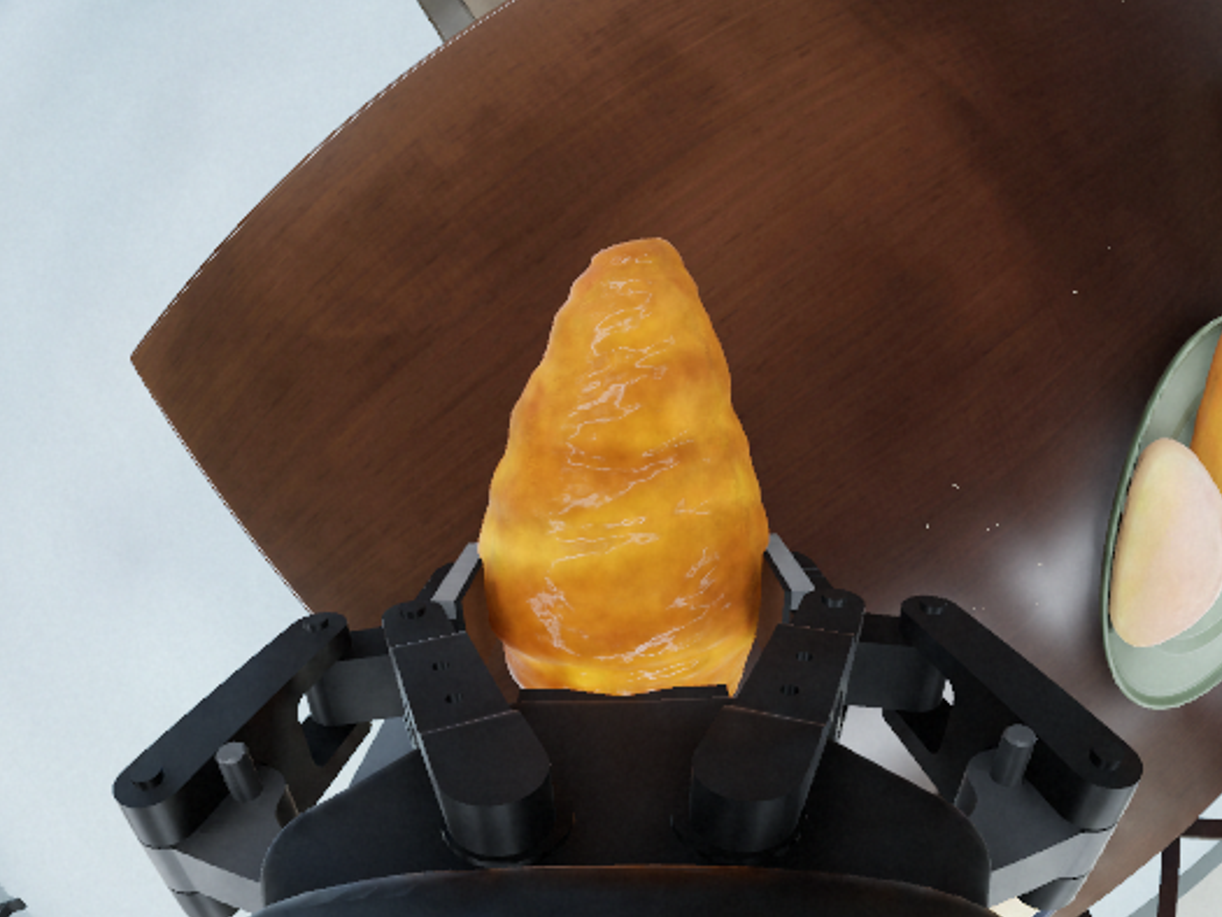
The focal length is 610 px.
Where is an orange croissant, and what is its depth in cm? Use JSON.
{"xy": [608, 601], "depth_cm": 12.1}
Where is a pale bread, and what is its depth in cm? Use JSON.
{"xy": [1183, 573], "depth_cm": 20.0}
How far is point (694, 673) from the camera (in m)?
0.131
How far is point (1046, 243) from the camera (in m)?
0.220
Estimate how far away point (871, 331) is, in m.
0.238
